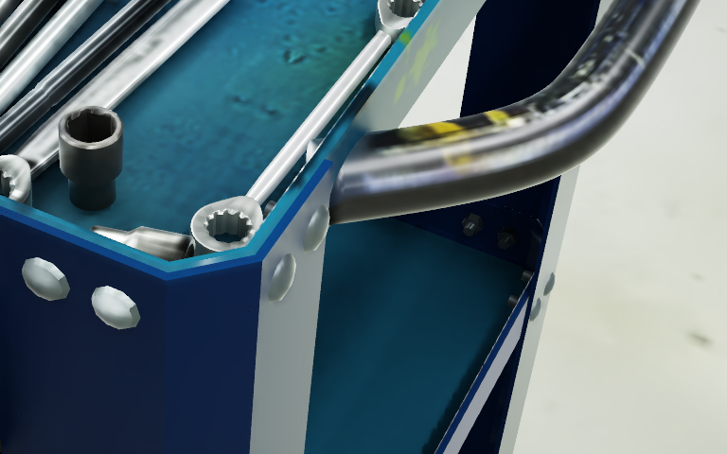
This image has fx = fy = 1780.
the spot at pixel (635, 432) depth: 143.8 cm
true distance the upright socket seen at (88, 126) to the spot at pixel (194, 91): 5.1 cm
the spot at pixel (629, 252)/the spot at pixel (346, 75) closer to camera: The spot at pixel (346, 75)
